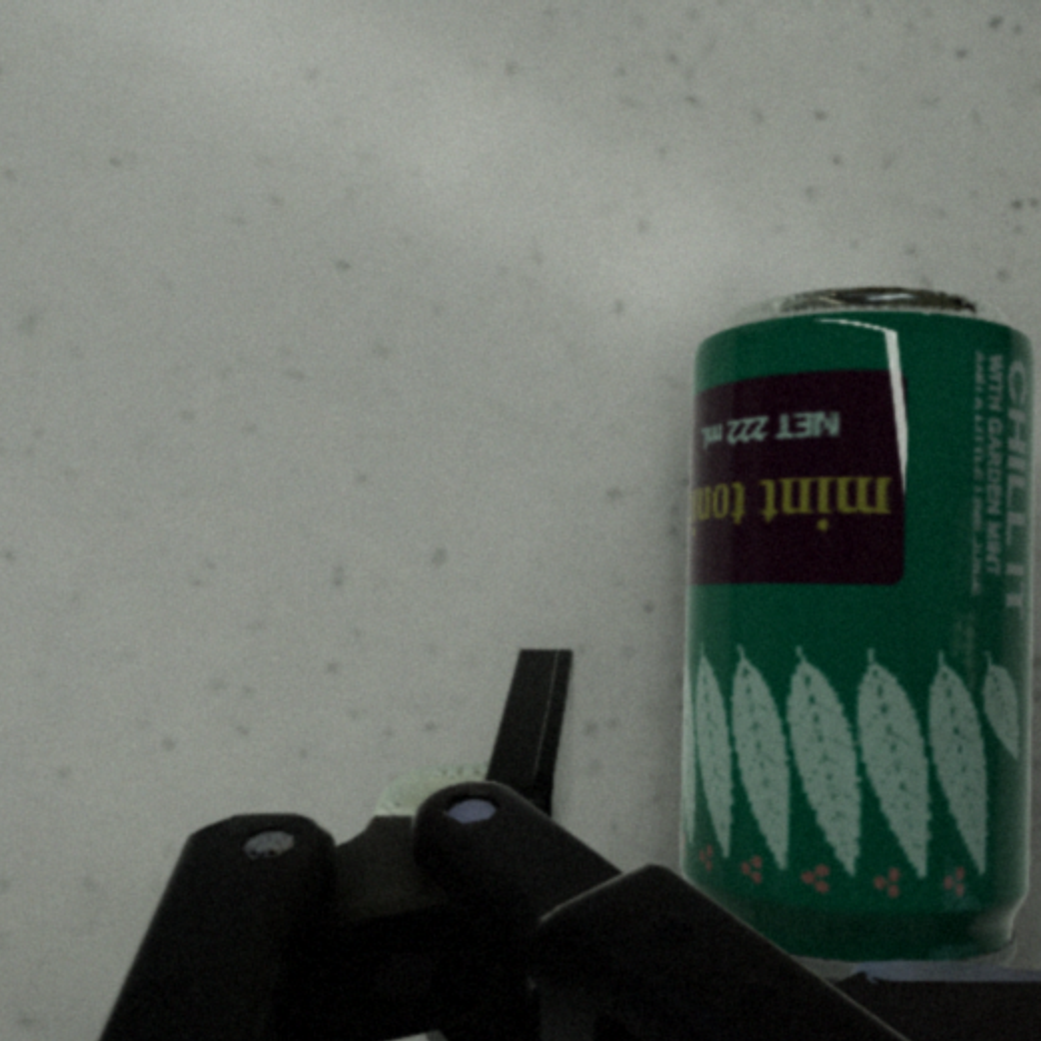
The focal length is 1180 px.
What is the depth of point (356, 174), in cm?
23.6
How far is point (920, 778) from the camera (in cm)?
17.2
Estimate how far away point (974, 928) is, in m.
0.18
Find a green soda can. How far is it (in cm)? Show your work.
Position in the image: (896, 504)
Opposite edges: (685, 631), (1032, 636)
Size in the image = √((1032 − 685)² + (636 − 631)²) = 347 px
Physical size ≈ 5.4 cm
Depth = focal length × physical size / size in the image = 1180 × 5.4 / 347 = 18.4 cm
